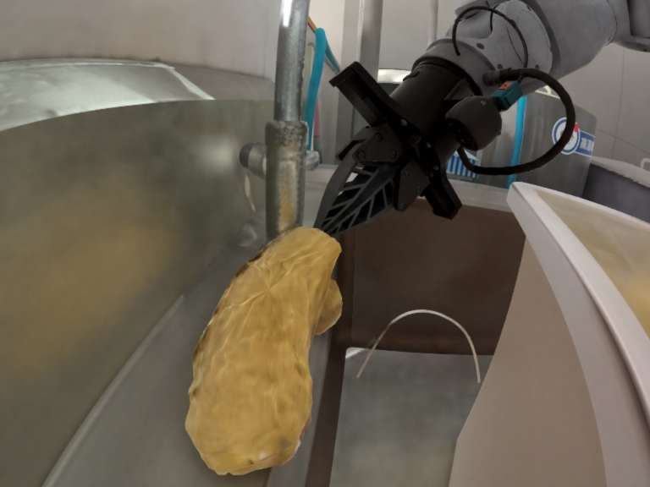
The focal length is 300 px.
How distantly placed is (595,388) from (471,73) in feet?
0.678

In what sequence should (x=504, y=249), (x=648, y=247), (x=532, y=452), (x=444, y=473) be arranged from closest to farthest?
(x=532, y=452) < (x=648, y=247) < (x=444, y=473) < (x=504, y=249)

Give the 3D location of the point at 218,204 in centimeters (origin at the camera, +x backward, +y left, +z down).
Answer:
(-20.0, 7.5, -2.8)

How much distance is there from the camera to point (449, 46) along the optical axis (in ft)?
0.598

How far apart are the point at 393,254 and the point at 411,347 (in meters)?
0.170

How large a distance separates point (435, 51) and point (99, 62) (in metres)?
0.225

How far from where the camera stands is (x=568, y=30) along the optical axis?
0.550 ft

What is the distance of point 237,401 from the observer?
7.6 cm

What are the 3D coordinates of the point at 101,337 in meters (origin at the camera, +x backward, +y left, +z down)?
(-0.094, 0.092, 0.039)

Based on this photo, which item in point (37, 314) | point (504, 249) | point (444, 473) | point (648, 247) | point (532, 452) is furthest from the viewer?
point (504, 249)

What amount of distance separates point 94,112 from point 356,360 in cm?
43.6

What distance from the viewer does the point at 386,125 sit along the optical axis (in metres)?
0.181

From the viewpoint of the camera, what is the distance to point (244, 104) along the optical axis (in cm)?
21.0

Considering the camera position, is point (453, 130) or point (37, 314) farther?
point (453, 130)

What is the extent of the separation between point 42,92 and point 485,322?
551mm

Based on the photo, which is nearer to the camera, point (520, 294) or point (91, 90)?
point (91, 90)

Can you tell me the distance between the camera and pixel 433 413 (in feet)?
1.110

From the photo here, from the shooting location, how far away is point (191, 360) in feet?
0.389

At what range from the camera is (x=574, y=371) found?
0.292ft

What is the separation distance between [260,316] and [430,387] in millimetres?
370

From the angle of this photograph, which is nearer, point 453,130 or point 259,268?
point 259,268

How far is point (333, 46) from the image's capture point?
4.146ft

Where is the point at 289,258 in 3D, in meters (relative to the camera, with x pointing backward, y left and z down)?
(-0.150, 0.018, 0.007)
